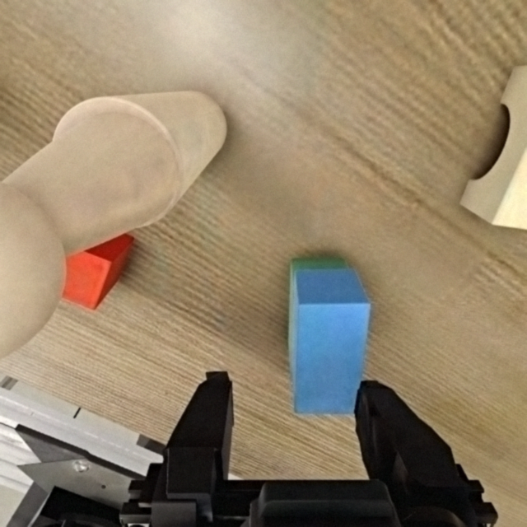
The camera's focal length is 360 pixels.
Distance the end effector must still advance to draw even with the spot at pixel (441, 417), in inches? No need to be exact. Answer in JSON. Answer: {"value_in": 3}
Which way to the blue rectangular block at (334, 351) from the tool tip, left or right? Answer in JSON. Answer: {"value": "right"}
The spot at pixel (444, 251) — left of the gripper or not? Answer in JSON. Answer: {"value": false}
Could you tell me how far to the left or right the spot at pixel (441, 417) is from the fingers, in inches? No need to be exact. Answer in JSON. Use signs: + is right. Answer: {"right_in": 4}
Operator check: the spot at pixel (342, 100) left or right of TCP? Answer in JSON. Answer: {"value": "right"}
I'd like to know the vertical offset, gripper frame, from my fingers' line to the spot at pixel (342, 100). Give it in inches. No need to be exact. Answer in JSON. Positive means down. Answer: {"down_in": -4}
